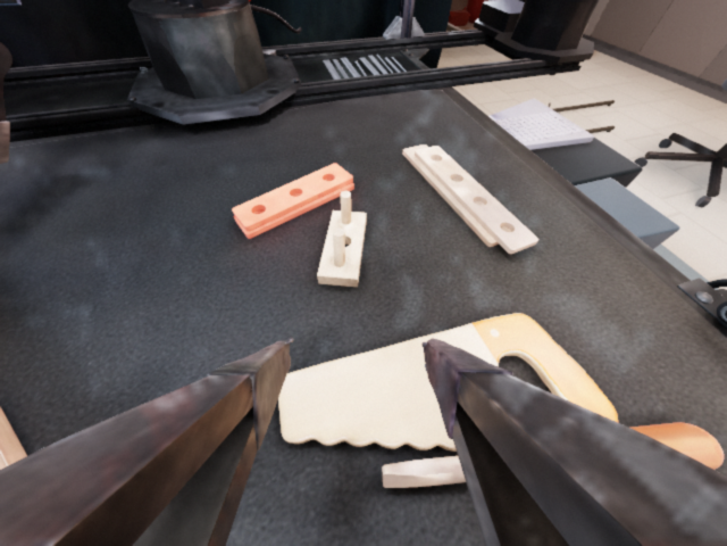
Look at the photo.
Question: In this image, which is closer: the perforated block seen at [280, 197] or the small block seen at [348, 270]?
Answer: the small block

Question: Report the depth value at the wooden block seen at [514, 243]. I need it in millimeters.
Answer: 211 mm

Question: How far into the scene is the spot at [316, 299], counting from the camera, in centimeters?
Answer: 19.3 cm

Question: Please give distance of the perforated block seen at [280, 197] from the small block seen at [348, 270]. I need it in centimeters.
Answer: 10.0 cm

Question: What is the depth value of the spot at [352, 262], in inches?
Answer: 7.9 in

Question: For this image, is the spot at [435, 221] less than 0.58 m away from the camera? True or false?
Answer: true

